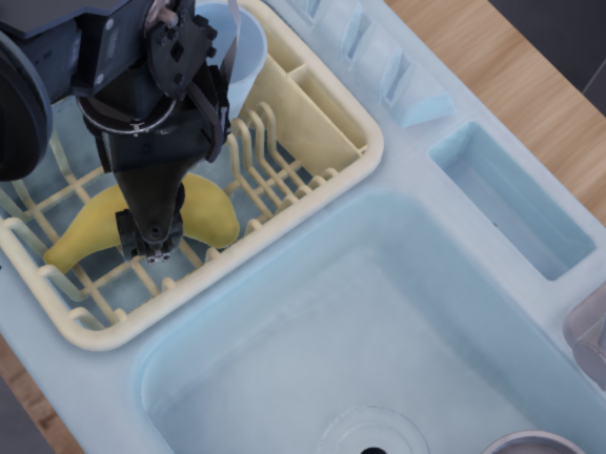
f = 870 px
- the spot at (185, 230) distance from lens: 45.5 cm
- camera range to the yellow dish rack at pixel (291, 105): 46.3 cm
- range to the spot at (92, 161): 49.7 cm
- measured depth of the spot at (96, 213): 44.7 cm
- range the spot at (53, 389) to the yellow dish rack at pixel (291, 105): 18.7 cm
